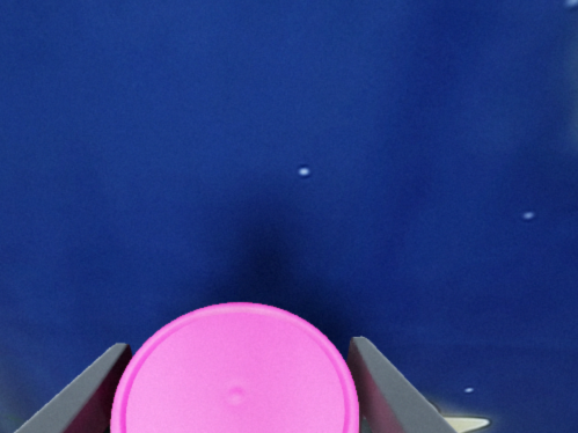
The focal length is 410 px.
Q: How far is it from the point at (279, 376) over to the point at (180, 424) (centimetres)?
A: 1.9 cm
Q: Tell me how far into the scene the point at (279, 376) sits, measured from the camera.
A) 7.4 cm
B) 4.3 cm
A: A
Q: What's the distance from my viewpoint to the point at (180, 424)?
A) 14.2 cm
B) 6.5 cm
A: B
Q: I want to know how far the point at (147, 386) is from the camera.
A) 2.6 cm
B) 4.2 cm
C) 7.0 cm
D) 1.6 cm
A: C
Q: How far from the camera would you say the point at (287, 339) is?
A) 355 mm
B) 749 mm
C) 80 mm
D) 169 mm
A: C
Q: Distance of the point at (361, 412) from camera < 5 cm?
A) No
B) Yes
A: A
